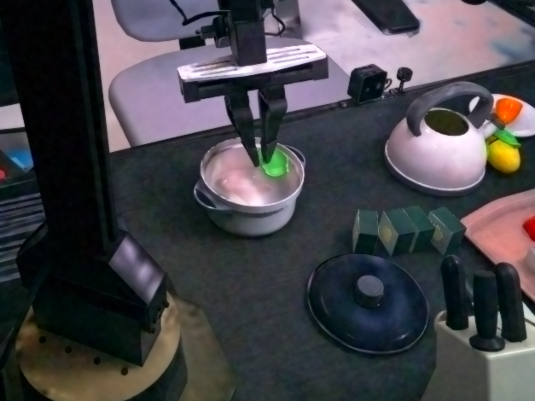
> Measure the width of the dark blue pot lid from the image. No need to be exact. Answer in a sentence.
It measures about 0.12 m.
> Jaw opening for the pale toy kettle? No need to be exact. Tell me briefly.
Maybe 0.11 m.
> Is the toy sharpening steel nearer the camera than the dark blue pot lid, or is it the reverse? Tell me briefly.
Closer: the toy sharpening steel
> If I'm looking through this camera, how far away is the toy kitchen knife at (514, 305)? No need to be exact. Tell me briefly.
Depth: 0.42 m.
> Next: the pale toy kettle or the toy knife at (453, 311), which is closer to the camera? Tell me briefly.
The toy knife, I think.
